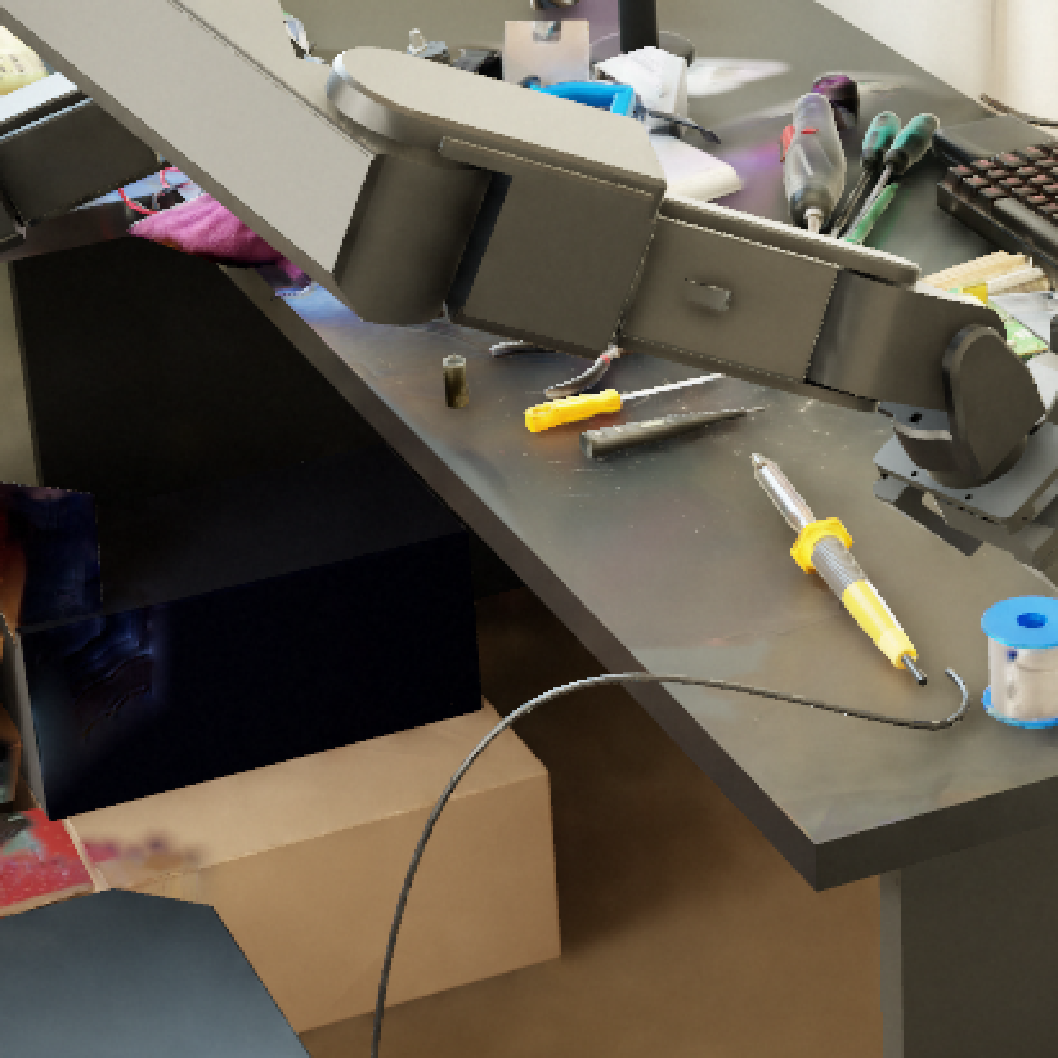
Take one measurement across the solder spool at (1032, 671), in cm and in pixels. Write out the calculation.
Real size ≈ 7.4 cm
Endpoints: (1032, 597), (1032, 728)
Size in the image = 728 - 597 = 131 px
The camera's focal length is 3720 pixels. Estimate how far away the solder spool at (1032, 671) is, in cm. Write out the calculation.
Distance from the camera = focal length · real size / size in the image = 3720 · 7.4 / 131 = 210.1 cm
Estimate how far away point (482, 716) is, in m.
3.228
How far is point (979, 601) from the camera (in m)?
2.196
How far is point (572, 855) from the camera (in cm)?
337.8
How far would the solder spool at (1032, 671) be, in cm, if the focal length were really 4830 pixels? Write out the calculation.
Distance from the camera = focal length · real size / size in the image = 4830 · 7.4 / 131 = 272.8 cm
